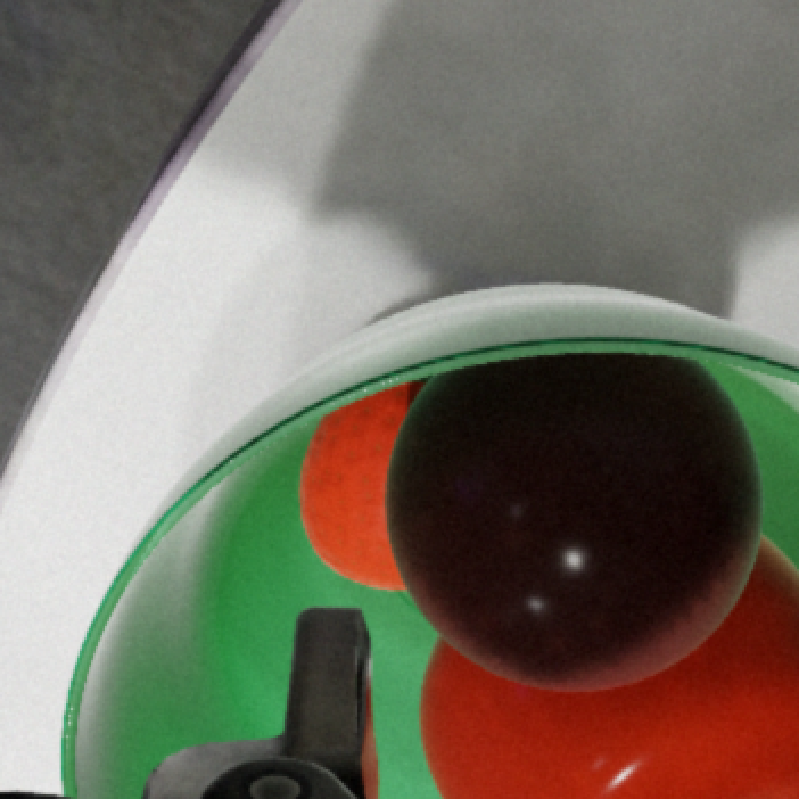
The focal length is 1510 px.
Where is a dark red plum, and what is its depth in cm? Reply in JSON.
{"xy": [533, 504], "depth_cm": 19.6}
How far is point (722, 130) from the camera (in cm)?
26.3
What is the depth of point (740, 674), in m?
0.232
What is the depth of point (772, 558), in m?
0.253
